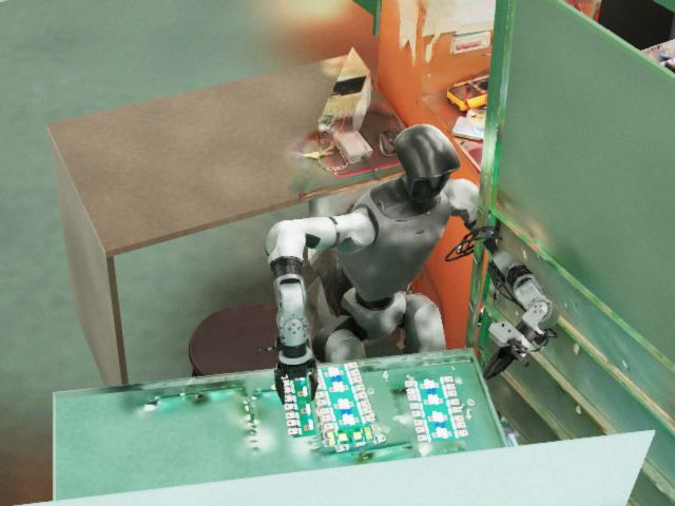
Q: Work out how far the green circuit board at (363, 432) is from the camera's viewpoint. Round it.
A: 245 centimeters
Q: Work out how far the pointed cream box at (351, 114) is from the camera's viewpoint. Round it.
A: 331 centimeters
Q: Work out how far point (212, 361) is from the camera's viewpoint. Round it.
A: 314 centimeters
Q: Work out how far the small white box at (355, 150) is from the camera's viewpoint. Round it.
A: 331 centimeters
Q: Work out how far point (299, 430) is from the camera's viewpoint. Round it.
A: 240 centimeters
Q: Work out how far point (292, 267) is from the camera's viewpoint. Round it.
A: 237 centimeters
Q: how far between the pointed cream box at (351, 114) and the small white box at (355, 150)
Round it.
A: 10 centimeters
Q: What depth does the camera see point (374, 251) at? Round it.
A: 260 centimeters
